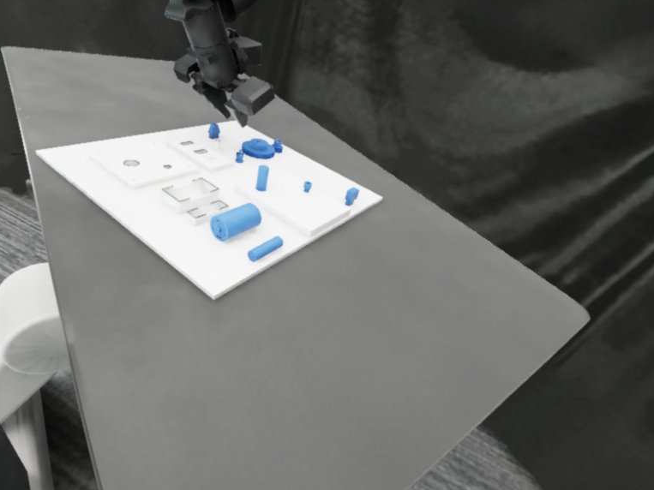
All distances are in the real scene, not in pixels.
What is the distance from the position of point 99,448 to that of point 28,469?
0.611 meters

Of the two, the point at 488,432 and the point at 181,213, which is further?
the point at 488,432

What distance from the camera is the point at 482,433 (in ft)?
3.851

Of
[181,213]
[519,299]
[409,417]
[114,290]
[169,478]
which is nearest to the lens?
[169,478]

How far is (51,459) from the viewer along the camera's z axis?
856 mm

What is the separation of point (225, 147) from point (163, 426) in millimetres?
517

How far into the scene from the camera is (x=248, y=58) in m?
0.593

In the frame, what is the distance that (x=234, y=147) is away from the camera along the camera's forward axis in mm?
685

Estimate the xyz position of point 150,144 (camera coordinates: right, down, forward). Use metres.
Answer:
(-0.292, -0.166, 0.599)

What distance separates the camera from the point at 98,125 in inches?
25.33

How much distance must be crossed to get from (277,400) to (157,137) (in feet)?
1.752

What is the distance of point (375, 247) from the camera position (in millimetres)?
533

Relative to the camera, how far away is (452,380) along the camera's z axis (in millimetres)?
371

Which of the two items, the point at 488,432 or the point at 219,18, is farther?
the point at 488,432

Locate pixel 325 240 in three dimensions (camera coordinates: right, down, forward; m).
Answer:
(-0.002, -0.007, 0.520)

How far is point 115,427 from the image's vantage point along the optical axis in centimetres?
26.5

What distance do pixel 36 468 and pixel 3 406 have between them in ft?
0.443
